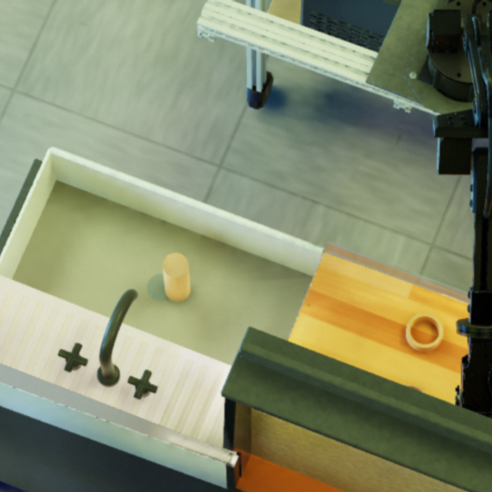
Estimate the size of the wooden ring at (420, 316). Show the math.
Actual size ≈ 4.2 cm
Edge pixels: (424, 313), (424, 351)
Size in pixels = 351 − 313 = 38 px
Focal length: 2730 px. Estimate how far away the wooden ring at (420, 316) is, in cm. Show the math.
Depth = focal length × actual size / size in pixels = 2730 × 4.2 / 38 = 301.7 cm
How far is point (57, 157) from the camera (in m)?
3.15
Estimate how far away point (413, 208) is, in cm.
365.7
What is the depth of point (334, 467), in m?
2.91
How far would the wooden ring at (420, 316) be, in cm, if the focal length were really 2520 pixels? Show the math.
Depth = focal length × actual size / size in pixels = 2520 × 4.2 / 38 = 278.5 cm
